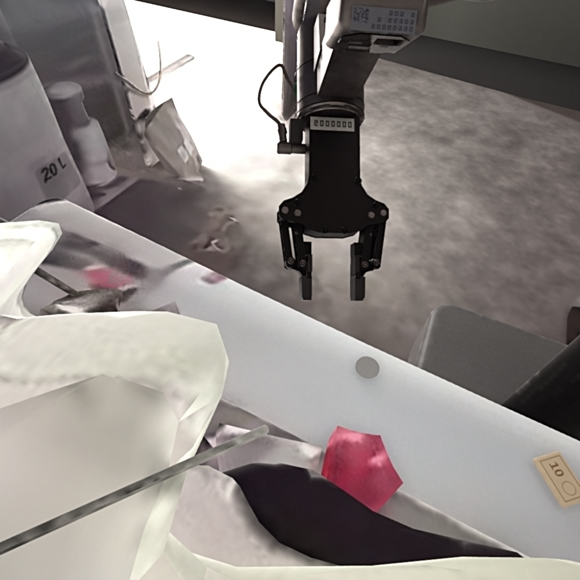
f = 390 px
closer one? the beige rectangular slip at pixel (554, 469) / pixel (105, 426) pixel (105, 426)
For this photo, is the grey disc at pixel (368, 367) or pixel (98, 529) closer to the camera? pixel (98, 529)
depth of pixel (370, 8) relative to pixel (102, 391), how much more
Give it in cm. 7.5cm
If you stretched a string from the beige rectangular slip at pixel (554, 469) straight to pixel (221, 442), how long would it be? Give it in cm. 27.1cm
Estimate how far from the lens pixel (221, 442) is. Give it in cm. 31.3cm
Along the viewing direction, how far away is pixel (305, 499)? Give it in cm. 19.7cm
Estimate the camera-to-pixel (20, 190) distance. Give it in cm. 115.9cm
